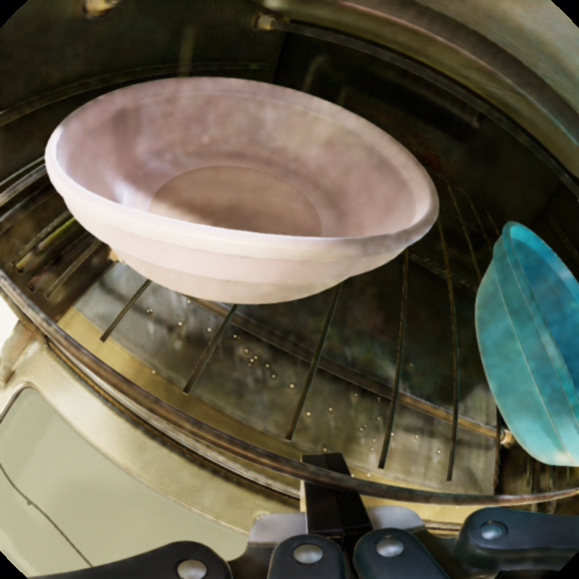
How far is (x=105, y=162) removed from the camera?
0.226 feet

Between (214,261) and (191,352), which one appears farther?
(191,352)

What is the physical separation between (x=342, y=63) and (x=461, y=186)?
0.17 m

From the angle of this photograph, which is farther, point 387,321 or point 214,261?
point 387,321

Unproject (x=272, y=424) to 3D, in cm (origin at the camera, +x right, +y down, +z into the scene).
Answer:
(-0.9, 6.9, 12.6)

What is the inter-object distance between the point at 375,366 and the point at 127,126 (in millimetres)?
185

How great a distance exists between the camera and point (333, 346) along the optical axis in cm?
16.6

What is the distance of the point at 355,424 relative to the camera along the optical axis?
13.6 cm

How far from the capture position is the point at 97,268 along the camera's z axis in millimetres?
142

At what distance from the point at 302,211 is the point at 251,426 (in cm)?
10.5

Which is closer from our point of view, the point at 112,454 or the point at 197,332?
the point at 112,454

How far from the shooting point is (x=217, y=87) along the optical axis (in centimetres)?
9.7

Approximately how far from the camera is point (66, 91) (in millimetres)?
60

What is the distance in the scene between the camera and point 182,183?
0.10 meters

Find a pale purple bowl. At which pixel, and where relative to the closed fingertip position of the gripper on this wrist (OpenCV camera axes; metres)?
(225, 185), offset (-0.037, -0.103, 0.033)

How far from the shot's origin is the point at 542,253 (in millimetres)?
100

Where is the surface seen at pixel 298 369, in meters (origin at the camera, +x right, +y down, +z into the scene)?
(0.005, 0.046, 0.150)

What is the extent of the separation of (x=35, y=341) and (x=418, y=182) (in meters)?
0.21
